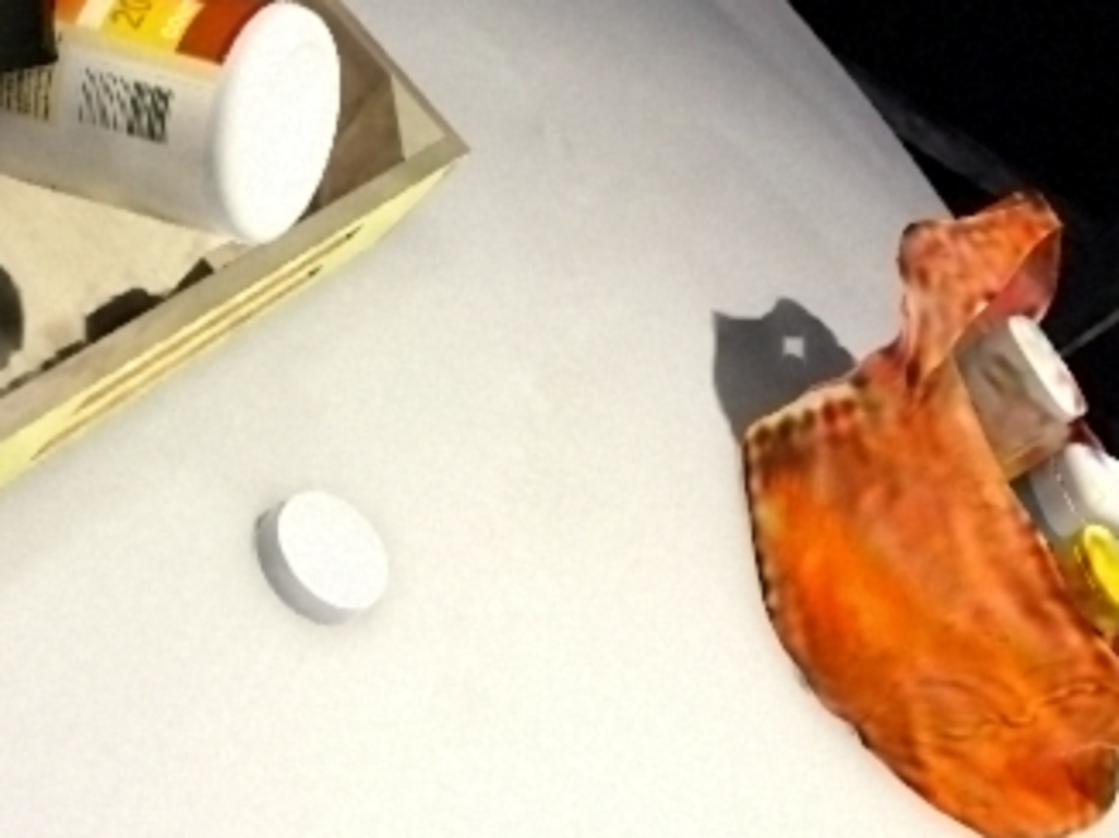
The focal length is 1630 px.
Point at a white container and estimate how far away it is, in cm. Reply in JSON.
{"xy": [193, 128], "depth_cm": 34.8}
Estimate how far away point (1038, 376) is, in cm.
61.5
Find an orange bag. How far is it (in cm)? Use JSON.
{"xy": [949, 657], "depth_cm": 58.9}
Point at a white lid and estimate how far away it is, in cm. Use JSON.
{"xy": [334, 568], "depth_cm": 47.2}
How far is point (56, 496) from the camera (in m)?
0.434
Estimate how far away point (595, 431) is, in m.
0.619
